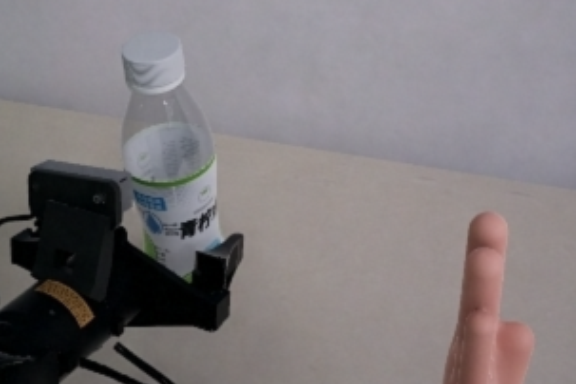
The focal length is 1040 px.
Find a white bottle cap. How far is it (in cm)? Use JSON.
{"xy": [147, 54], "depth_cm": 68.4}
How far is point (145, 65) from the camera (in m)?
0.677
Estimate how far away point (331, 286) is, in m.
0.809
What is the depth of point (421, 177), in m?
0.903
